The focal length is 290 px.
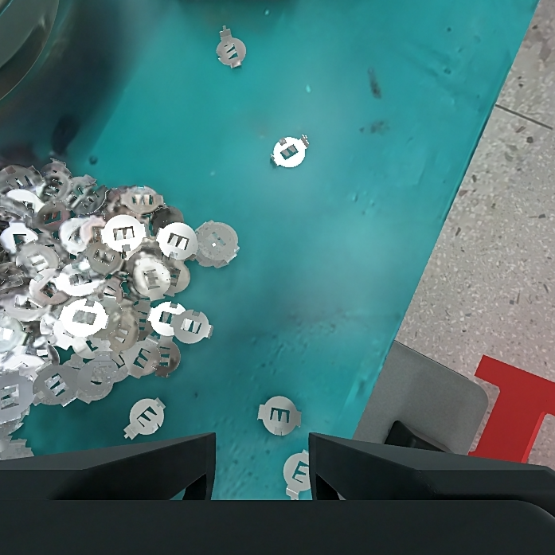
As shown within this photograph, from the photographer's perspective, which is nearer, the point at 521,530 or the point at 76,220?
the point at 521,530

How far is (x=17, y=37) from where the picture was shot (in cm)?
11.9

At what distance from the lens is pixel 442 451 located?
0.592m

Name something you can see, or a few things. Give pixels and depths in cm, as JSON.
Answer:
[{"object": "metal disc", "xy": [279, 401], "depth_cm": 14.8}]

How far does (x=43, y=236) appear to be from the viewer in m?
0.144

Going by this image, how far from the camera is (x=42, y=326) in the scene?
14.4 cm

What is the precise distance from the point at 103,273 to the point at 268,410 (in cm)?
10.9

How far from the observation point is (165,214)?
0.495 feet

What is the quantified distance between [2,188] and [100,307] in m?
0.082

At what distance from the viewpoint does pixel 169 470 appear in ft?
0.189

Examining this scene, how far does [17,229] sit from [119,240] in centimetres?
5.8

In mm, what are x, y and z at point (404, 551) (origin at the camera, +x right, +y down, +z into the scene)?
(11, 23, 26)

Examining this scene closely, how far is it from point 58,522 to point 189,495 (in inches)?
2.74

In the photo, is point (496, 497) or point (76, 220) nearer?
point (496, 497)

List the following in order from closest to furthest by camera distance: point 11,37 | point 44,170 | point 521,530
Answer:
point 521,530 < point 11,37 < point 44,170

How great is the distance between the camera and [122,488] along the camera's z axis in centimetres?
4.1

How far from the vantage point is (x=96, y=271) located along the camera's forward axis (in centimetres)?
14.4

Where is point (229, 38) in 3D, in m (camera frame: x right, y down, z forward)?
(-0.029, -0.144, 0.166)
